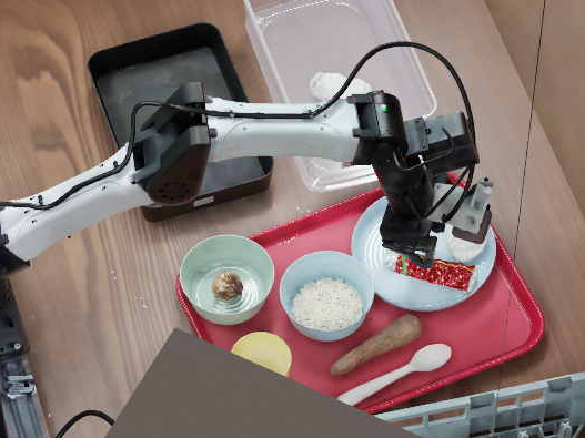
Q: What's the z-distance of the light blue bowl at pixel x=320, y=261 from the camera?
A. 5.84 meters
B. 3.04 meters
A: B
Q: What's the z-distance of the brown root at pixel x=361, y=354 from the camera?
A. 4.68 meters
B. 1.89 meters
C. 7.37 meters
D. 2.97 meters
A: D
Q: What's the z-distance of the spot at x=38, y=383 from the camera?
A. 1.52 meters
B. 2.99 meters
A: B
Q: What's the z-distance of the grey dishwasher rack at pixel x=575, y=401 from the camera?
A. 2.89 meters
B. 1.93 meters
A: A
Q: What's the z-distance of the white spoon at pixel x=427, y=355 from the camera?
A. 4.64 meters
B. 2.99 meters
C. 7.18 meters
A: B
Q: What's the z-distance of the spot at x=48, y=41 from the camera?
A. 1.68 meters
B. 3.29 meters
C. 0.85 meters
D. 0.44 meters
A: B
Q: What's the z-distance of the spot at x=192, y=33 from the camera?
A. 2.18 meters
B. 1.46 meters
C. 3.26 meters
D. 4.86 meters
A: C
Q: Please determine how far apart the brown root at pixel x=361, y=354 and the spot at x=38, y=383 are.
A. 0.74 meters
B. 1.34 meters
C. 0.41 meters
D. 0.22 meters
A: C
